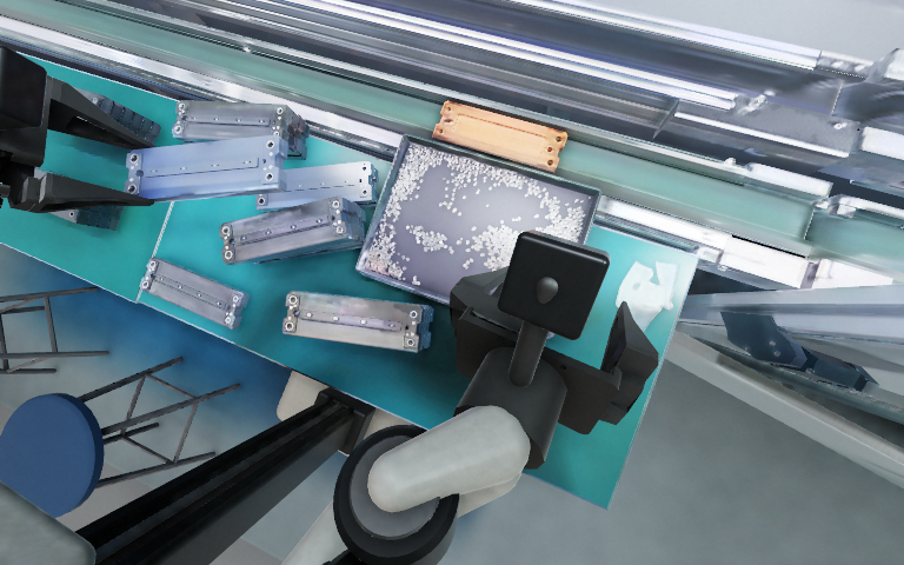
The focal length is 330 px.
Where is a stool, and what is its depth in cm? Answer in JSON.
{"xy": [44, 463], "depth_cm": 87.2}
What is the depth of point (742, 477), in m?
1.021
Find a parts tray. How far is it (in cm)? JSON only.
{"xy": [424, 208], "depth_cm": 44.0}
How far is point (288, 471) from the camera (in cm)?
65.5
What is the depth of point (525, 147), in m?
0.426
